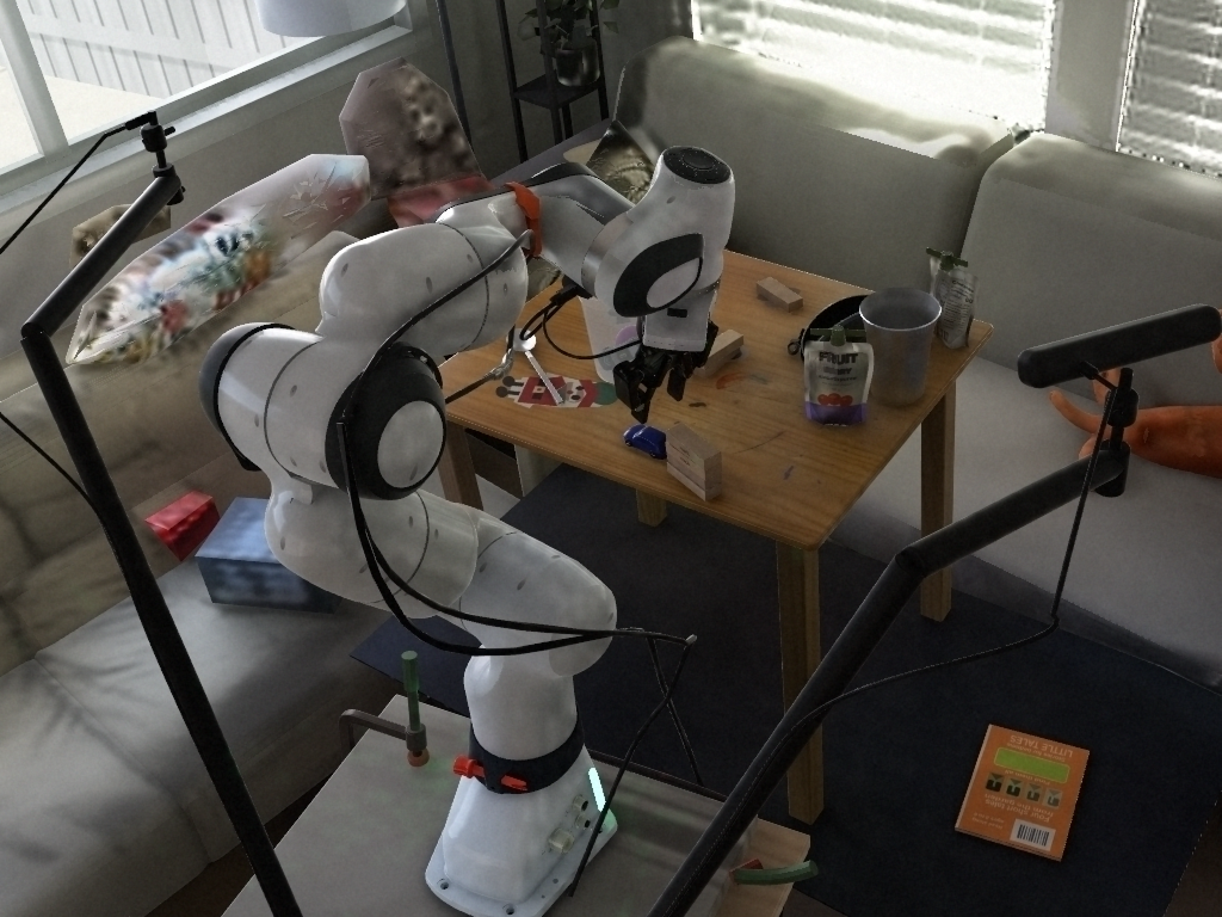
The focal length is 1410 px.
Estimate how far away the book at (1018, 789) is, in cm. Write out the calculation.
Real size ≈ 13.8 cm
Opposite edges: (971, 776), (1075, 806)
Size in pixels = √((1075 − 971)² + (806 − 776)²) = 108 px
Distance from the camera = focal length × real size / size in pixels = 1410 × 13.8 / 108 = 180.2 cm
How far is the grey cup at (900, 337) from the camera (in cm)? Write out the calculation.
Real size ≈ 14.2 cm
Opposite edges: (900, 288), (900, 404)
Size in pixels = 404 − 288 = 116 px
Distance from the camera = focal length × real size / size in pixels = 1410 × 14.2 / 116 = 172.6 cm
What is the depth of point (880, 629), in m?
1.049
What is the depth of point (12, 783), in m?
2.179
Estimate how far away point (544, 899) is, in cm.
146.4
